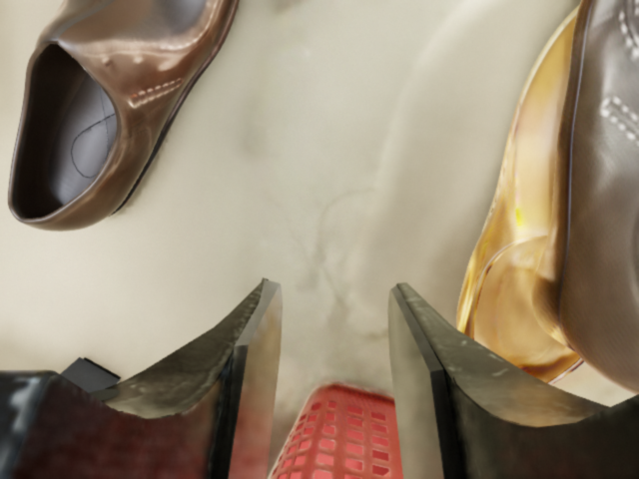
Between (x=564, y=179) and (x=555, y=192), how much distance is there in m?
0.011

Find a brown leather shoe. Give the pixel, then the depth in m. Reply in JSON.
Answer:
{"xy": [163, 51], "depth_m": 0.334}

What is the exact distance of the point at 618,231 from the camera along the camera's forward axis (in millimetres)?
266

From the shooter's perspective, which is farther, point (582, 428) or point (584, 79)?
point (584, 79)

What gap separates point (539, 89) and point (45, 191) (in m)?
0.352

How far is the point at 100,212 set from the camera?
388 mm

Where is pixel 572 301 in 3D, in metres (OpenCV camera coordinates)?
(0.139, 0.034, 0.299)

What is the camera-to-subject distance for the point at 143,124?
0.359 metres

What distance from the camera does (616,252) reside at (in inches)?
10.55

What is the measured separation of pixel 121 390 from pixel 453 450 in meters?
0.049

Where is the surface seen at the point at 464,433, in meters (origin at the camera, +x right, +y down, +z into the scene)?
(0.020, 0.027, 0.077)

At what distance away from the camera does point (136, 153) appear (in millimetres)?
372

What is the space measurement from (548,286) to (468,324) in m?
0.053

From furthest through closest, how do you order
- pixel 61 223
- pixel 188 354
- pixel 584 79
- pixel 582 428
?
pixel 61 223 > pixel 584 79 > pixel 188 354 > pixel 582 428

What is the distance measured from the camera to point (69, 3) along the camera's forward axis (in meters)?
0.325

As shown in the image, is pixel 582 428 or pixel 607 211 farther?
pixel 607 211

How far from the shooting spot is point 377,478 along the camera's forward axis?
37.1cm

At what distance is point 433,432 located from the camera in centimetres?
8.6
